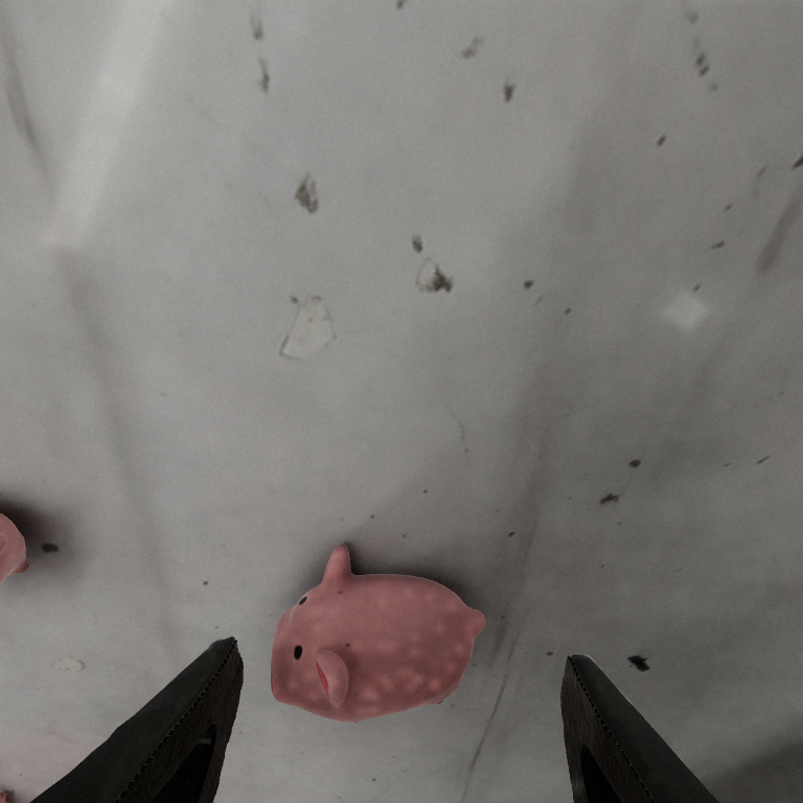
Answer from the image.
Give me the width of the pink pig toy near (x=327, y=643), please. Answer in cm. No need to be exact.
4
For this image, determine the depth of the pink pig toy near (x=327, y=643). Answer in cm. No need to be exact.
10
